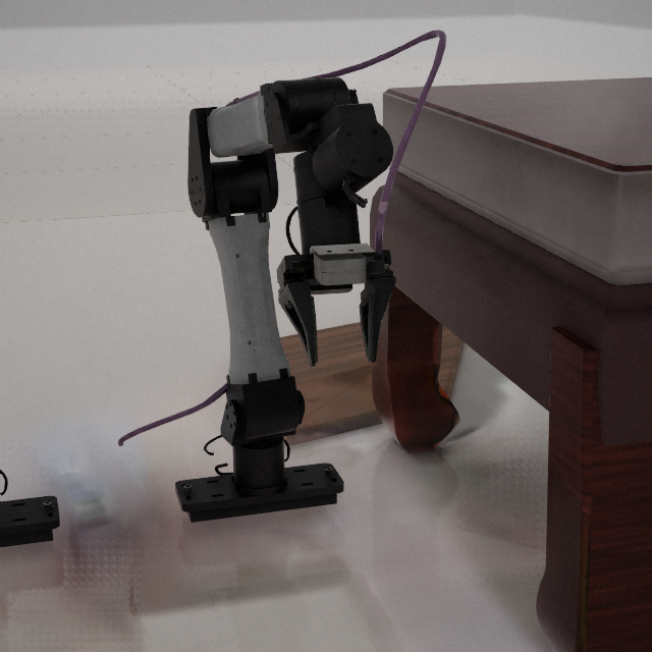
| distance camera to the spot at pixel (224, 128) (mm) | 1314 |
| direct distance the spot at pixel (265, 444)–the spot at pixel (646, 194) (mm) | 610 |
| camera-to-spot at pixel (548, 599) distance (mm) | 1111 |
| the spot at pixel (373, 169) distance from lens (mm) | 1068 |
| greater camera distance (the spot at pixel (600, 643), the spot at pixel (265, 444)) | spot at pixel (265, 444) |
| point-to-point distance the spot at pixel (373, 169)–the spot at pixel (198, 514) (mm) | 538 |
